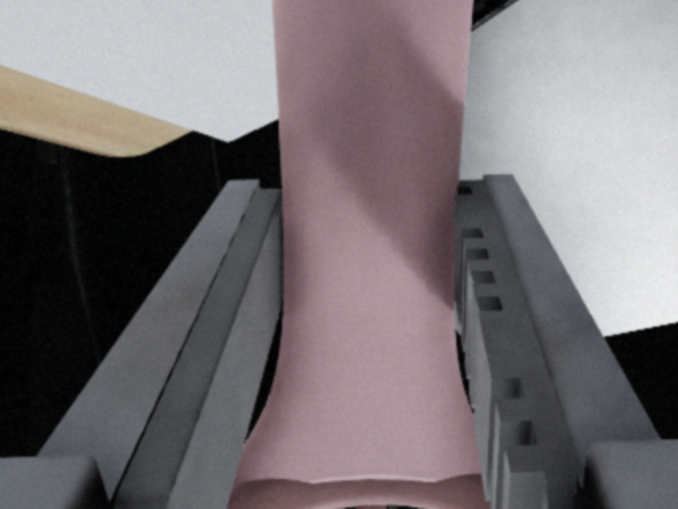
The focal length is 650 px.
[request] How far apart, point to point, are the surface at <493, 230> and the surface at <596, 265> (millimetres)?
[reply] ~79 mm
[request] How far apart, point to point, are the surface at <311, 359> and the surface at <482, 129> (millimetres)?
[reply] ~75 mm
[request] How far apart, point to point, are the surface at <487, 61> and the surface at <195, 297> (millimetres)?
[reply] ~83 mm
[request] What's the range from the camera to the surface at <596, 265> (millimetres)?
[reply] ~132 mm
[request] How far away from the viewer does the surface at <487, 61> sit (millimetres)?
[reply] ~117 mm
